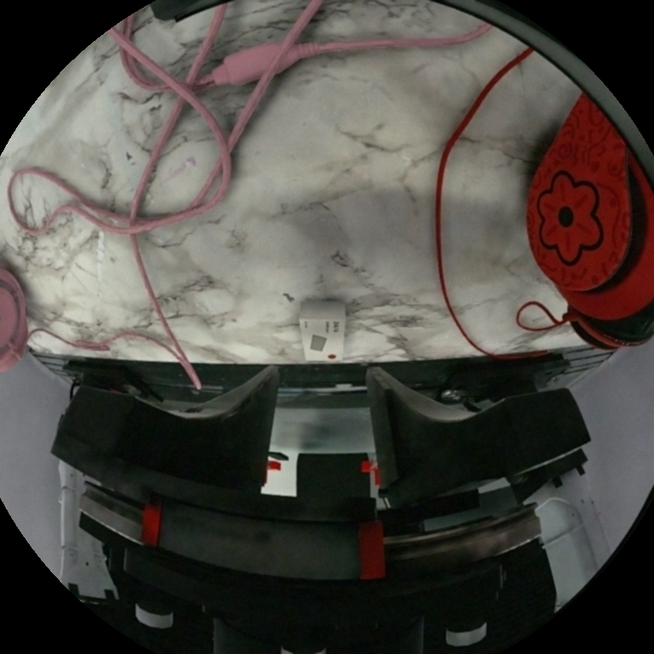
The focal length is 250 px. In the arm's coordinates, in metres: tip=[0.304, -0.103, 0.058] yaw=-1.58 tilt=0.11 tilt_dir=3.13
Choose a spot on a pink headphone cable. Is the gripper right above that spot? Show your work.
Pink headphone cable: at (261, 60)
Going straight down, the gripper lands at: (325, 297)
Error right in the picture ≈ -0.021 m
Error up in the picture ≈ 0.141 m
Picture right, in the arm's axes = (cos(yaw), sin(yaw)) = (cos(-1.58), sin(-1.58)) = (-0.009, -1.000)
Picture up, in the arm's axes = (-sin(yaw), cos(yaw)) = (1.000, -0.009)
Move = error right × picture right + error up × picture up = -0.021 × (-0.009, -1.000) + 0.141 × (1.000, -0.009) = (0.141, 0.020) m
New position = tip + move = (0.304, -0.103) + (0.141, 0.020) = (0.445, -0.083) m
Length of the move = √(0.141² + 0.020²) = 0.142 m
Lined up (within 0.02 m)? 0.142 ≥ 0.02, so no
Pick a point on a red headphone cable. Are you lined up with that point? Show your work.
Red headphone cable: at (442, 168)
Going straight down, the gripper lands at: (325, 297)
Error right in the picture ≈ 0.056 m
Error up in the picture ≈ 0.094 m
Picture right, in the arm's axes = (cos(yaw), sin(yaw)) = (cos(-1.58), sin(-1.58)) = (-0.009, -1.000)
Picture up, in the arm's axes = (-sin(yaw), cos(yaw)) = (1.000, -0.009)
Move = error right × picture right + error up × picture up = 0.056 × (-0.009, -1.000) + 0.094 × (1.000, -0.009) = (0.093, -0.057) m
New position = tip + move = (0.304, -0.103) + (0.093, -0.057) = (0.397, -0.160) m
Length of the move = √(0.093² + (-0.057)²) = 0.109 m
Lined up (within 0.02 m)? 0.109 ≥ 0.02, so no
